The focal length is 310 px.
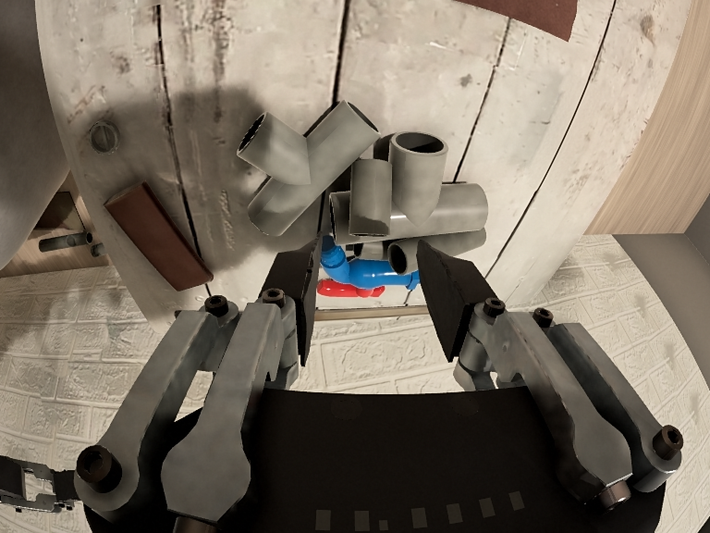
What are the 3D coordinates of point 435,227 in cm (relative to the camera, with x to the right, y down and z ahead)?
(4.9, -2.4, 18.1)

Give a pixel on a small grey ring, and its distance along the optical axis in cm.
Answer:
[91, 141], 12.0 cm

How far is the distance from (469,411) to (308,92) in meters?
0.15

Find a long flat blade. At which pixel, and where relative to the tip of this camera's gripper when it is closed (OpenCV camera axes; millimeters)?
(323, 314), offset (-35, 54, 146)

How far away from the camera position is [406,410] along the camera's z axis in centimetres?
4.5

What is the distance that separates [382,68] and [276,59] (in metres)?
0.05

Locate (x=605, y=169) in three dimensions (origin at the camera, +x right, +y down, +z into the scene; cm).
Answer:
(22.8, -8.8, 20.7)

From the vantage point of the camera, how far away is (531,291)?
0.34m

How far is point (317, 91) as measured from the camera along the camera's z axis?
0.14m

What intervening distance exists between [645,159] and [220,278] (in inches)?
38.34

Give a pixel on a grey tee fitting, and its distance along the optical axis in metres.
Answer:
(299,184), 0.151 metres

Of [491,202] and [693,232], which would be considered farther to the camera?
[693,232]

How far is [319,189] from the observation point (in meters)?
0.16

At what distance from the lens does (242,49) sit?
0.12m

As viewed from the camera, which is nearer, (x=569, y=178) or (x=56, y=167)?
(x=569, y=178)

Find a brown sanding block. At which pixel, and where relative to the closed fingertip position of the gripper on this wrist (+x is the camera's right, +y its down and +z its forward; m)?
(129, 213), offset (-0.146, -0.023, 0.022)

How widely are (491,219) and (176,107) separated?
0.23m

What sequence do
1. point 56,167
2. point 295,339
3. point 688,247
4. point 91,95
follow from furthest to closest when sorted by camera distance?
point 688,247
point 56,167
point 91,95
point 295,339

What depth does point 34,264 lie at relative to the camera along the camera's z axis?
17.15 inches

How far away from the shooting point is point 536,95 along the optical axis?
154mm

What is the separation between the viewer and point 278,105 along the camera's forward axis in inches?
5.56
